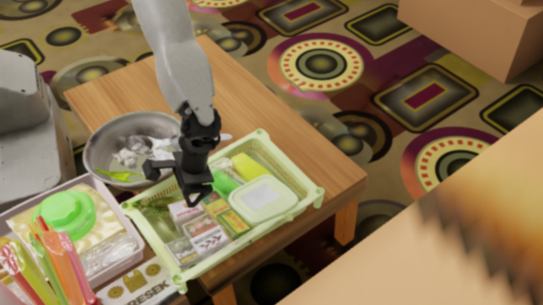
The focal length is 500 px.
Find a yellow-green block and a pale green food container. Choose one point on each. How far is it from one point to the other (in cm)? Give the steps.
Yellow-green block: pixel (247, 169), depth ≈ 129.8 cm
Pale green food container: pixel (267, 193), depth ≈ 122.6 cm
Difference in the image plane ≈ 8.4 cm
Depth difference = 129.8 − 122.6 = 7.2 cm
Total distance = √(difference in the image plane² + depth difference²) = √(8.4² + 7.2²) = 11.1 cm
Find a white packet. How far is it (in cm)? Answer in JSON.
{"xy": [145, 295], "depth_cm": 109.5}
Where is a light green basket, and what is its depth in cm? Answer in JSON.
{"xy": [167, 232], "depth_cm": 121.3}
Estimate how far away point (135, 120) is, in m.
1.378
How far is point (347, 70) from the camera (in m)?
2.155
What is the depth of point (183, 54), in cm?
100.4
